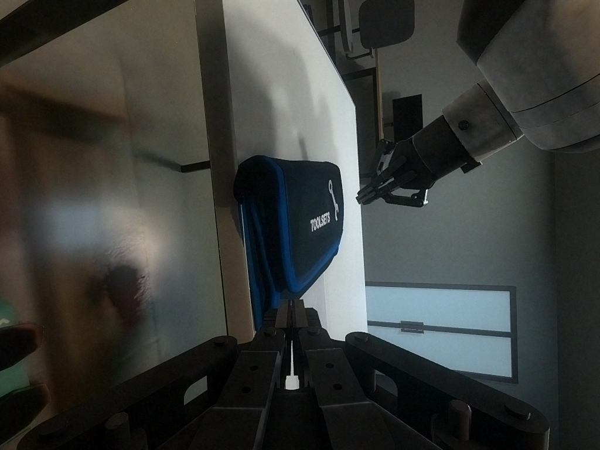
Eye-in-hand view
Check whether the end effector's approach axis comes within 40 millimetres of pixel 328,210. (yes/no)
Answer:
no
Identify whether the end effector should move up or down in the wrist image to point at pixel 494,6. Use a full sentence.
Answer:
Aiming the end effector at pixel 494,6 requires, in the camera image, a move up.
Alignment to pixel 334,233, two components please: lateral and vertical. Give it in mm. Use a full sentence.
Answer:
Lining the jaws up with pixel 334,233 requires a translation of 60 millimetres right and 23 millimetres up.
Sideways, where's pixel 494,6 compared to the fingertips (mm)? Tell me briefly.
Answer:
Measured left/right from the fingertips, pixel 494,6 sits 155 millimetres right.
How much approach distance remains between the fingertips and pixel 494,6 (mm)? Use a full sentence.
Answer:
The gripper's remaining advance to be level with pixel 494,6 is 69 millimetres.
How far in front of the tool tip does pixel 328,210 sit along the tool axis, ignoring sideways offset (mm)? Use a full sentence.
Answer:
The gripper's remaining advance to be level with pixel 328,210 is 185 millimetres.
